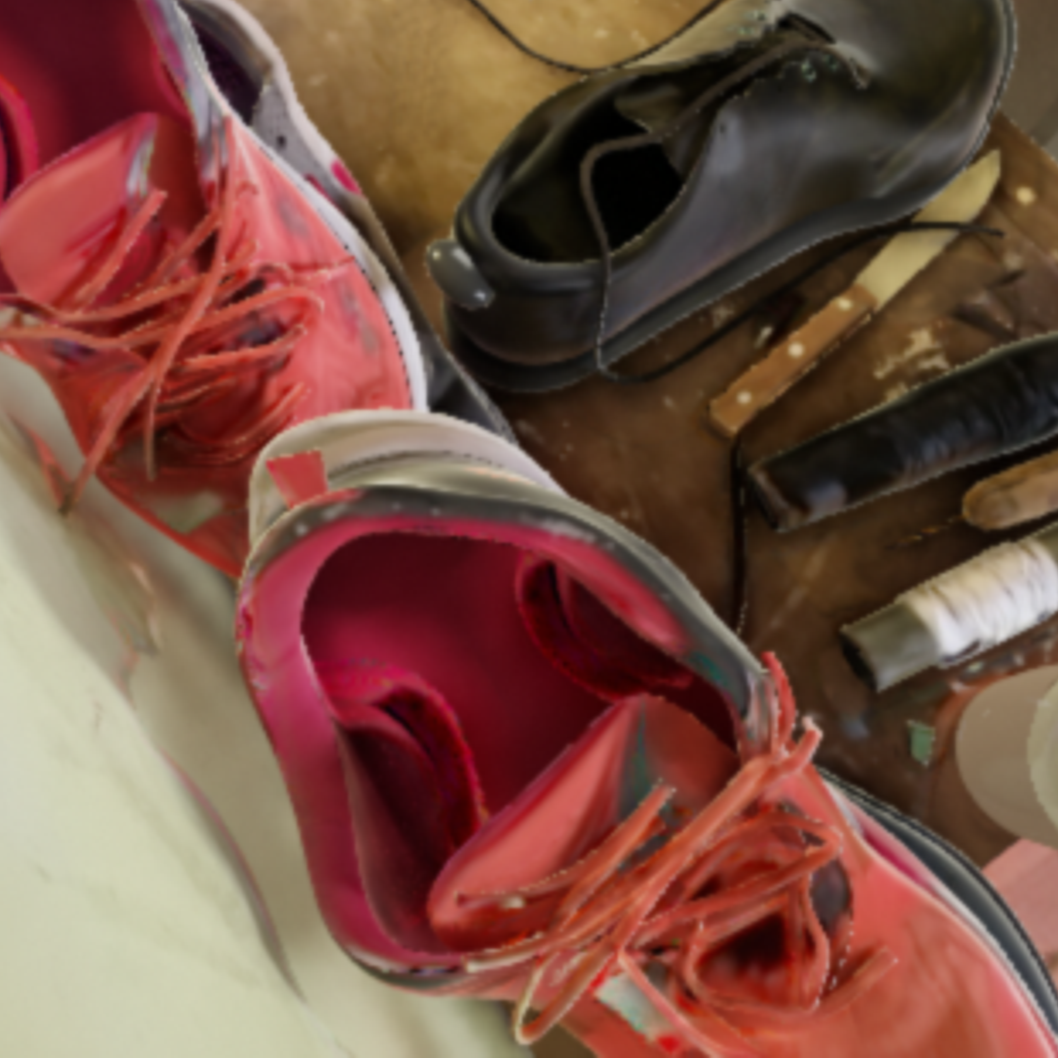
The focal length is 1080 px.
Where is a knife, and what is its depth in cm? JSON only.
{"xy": [854, 302], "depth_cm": 46.9}
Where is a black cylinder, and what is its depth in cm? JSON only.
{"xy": [919, 435], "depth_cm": 42.3}
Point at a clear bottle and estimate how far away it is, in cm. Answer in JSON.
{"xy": [1052, 776], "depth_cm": 33.0}
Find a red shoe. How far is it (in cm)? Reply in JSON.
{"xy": [42, 52], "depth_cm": 34.7}
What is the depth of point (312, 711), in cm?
26.6
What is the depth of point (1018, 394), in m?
0.420
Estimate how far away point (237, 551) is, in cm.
37.5
